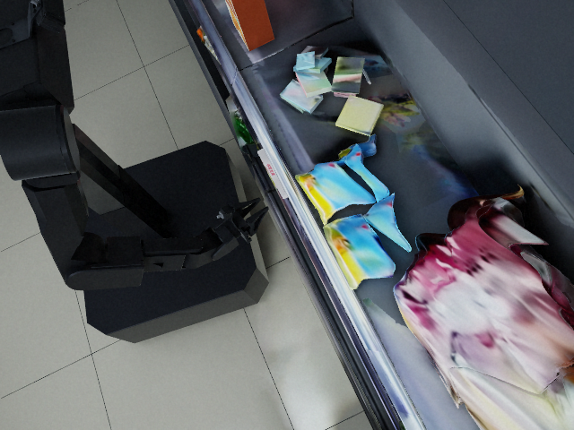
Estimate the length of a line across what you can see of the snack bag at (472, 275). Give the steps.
Physical size ~ 29.2 cm
Edges: (452, 205), (503, 380)
Apparent size = sqrt((503 - 452)**2 + (380 - 205)**2) = 182 px
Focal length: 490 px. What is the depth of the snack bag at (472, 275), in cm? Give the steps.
Distance from the camera = focal length * physical size / apparent size = 490 * 29.2 / 182 = 78.6 cm
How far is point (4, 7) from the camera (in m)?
0.913
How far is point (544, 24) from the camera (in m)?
0.568
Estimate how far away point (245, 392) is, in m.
1.705
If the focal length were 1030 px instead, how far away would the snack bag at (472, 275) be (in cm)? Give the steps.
Distance from the camera = focal length * physical size / apparent size = 1030 * 29.2 / 182 = 165.3 cm
